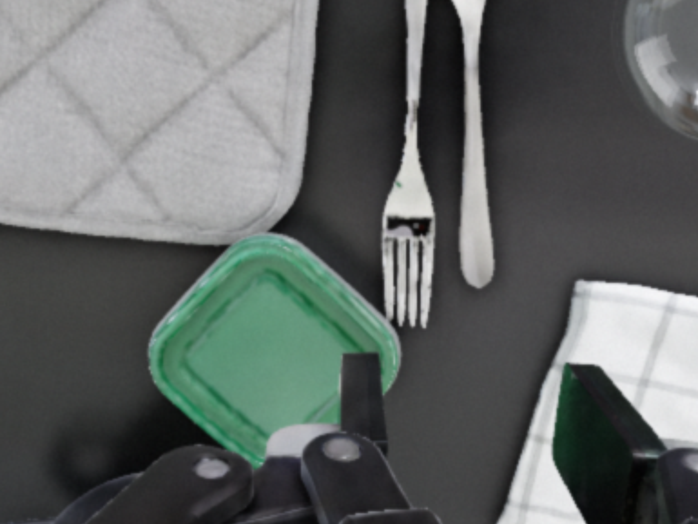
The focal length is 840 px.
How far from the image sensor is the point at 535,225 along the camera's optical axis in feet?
1.20

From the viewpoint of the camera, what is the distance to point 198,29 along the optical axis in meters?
0.35

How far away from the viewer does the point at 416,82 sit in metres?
0.34

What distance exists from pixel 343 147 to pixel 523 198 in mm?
80

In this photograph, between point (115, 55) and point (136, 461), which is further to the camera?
point (136, 461)

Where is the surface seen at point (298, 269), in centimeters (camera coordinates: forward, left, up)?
(34.4, 2.1, -0.3)

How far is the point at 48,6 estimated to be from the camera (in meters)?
0.35

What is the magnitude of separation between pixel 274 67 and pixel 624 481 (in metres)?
0.25

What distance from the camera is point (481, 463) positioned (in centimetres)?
39.8

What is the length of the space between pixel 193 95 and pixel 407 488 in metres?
0.21

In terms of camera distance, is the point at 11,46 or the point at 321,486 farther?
the point at 11,46

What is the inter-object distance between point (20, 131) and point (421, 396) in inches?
8.34

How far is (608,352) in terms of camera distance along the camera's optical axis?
1.225 ft

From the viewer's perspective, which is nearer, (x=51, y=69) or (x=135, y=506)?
(x=135, y=506)

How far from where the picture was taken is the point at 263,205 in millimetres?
363

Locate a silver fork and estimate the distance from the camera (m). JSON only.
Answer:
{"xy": [414, 209], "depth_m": 0.366}

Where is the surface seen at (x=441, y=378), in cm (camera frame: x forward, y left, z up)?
(38.8, -4.2, -5.3)

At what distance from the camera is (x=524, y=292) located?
14.75 inches
